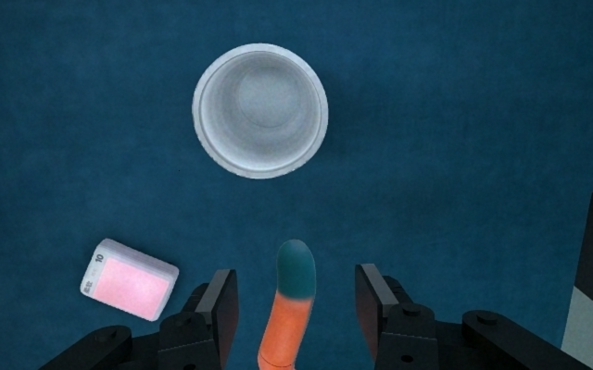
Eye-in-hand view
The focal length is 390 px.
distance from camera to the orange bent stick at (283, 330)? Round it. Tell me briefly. Roughly 0.18m.
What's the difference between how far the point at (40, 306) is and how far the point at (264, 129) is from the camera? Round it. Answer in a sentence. The point at (40, 306) is 0.07m farther back.
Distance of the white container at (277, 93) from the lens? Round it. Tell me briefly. About 0.31m.
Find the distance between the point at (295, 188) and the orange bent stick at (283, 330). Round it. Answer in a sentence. That's roughly 0.18m.
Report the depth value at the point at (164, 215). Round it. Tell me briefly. 0.35m, roughly.
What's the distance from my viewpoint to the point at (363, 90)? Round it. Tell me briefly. Estimated at 0.32m.
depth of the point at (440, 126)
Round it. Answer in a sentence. Its depth is about 0.33m.
